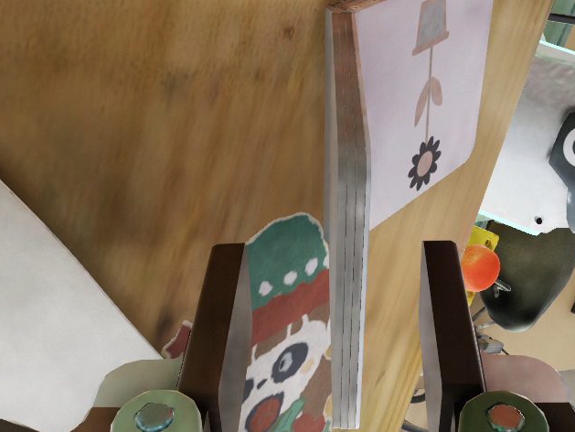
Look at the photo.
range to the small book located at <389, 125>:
21.9 centimetres
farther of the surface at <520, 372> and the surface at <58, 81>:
the surface at <58, 81>
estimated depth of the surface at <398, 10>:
20.0 centimetres
